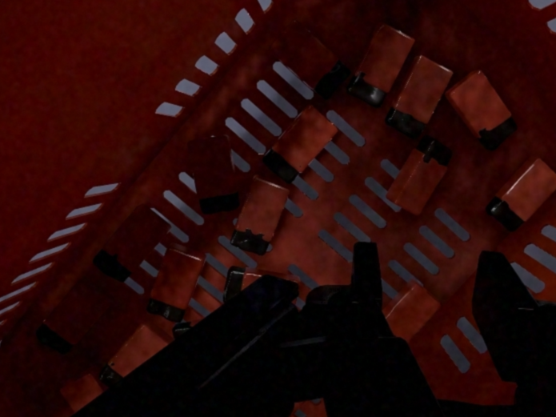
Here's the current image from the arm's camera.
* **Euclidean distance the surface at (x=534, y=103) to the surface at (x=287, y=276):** 17.9 cm
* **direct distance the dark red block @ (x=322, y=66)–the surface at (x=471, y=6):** 9.2 cm
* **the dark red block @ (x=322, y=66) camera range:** 28.8 cm
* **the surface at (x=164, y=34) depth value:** 20.6 cm
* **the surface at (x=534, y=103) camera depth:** 30.0 cm
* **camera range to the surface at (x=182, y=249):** 31.4 cm
